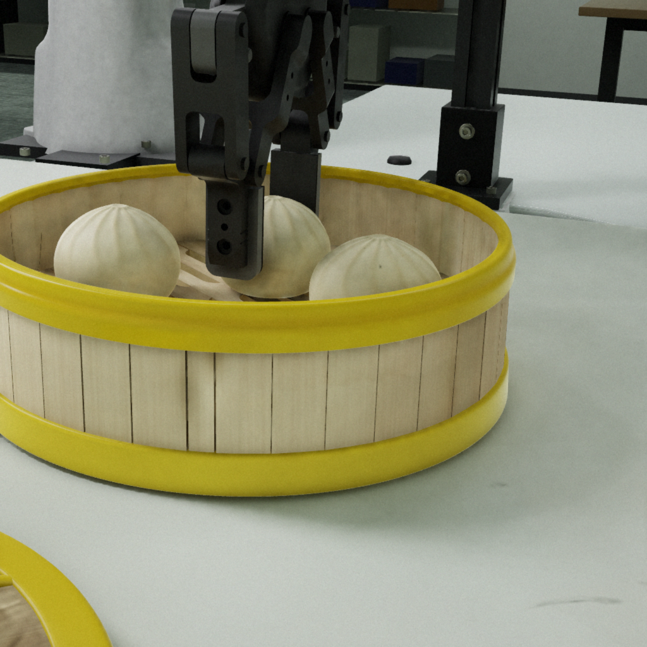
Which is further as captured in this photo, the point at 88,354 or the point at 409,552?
the point at 88,354

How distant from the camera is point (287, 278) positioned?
1.454ft

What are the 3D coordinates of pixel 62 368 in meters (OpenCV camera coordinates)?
(-0.086, 0.015, 0.352)

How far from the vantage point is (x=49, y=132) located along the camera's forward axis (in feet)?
2.922

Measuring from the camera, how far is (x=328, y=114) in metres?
0.486

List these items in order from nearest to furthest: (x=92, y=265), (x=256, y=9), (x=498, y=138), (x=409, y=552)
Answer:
(x=409, y=552)
(x=256, y=9)
(x=92, y=265)
(x=498, y=138)

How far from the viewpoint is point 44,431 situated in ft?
1.189

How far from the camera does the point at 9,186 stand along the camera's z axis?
751 millimetres

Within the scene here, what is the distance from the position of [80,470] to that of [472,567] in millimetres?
135

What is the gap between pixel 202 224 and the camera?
1.754 ft

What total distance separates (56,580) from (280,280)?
0.198 metres

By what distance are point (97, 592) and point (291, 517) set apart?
0.226ft

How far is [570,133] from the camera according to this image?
1.125 meters

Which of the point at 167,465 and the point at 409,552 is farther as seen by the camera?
the point at 167,465

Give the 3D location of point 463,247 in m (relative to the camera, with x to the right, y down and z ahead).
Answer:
(0.063, -0.034, 0.478)

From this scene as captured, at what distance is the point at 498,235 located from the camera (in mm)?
421

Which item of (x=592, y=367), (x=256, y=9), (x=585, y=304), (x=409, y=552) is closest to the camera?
(x=409, y=552)

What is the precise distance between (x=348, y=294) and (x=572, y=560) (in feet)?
0.414

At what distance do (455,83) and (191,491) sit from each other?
535 millimetres

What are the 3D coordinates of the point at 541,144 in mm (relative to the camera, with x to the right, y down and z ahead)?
(217, -179, 1060)

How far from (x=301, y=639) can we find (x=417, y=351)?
0.365ft

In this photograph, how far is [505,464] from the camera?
0.378m
